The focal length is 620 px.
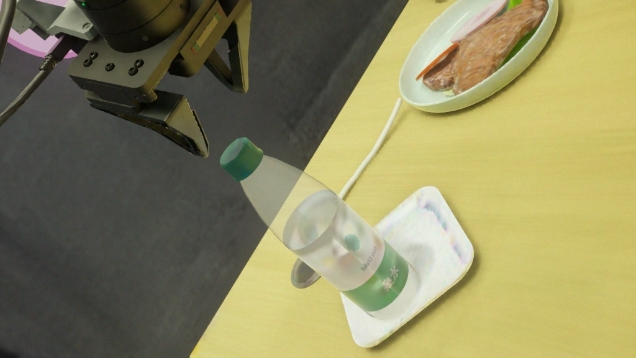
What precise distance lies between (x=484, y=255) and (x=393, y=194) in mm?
174

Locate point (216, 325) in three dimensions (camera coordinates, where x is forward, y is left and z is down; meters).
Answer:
(0.790, 0.130, 0.188)

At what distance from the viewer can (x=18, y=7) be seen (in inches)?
15.42

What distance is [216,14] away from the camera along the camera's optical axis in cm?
37.4

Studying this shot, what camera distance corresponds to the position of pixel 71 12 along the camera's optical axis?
387mm

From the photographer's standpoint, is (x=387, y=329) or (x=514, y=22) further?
(x=514, y=22)

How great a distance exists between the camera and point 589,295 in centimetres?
44.8

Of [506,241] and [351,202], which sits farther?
[351,202]

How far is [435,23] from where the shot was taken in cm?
83.0

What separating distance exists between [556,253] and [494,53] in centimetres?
27.8

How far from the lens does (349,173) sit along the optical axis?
0.79m

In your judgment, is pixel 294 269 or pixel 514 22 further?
pixel 294 269

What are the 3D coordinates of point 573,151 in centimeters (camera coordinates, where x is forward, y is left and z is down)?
(54.7, -22.7, -2.4)

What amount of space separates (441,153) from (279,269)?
249 mm

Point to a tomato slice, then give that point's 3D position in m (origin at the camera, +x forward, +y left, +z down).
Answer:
(421,76), at (0.758, -0.127, -0.126)

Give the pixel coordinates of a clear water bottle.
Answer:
(349,245)

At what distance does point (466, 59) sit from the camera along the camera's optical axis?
0.71 m

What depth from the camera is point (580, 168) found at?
0.53 m

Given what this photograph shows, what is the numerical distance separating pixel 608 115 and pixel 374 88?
0.40 m
